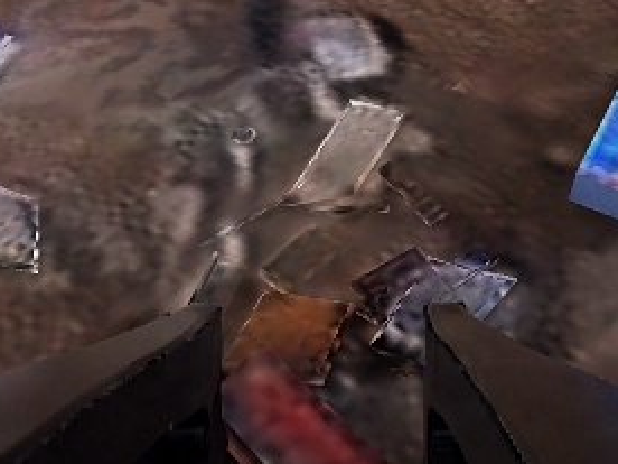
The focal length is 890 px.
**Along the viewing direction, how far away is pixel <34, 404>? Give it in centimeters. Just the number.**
6.3

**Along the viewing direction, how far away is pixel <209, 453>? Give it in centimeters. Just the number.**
10.0

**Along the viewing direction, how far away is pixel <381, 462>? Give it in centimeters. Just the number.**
10.2

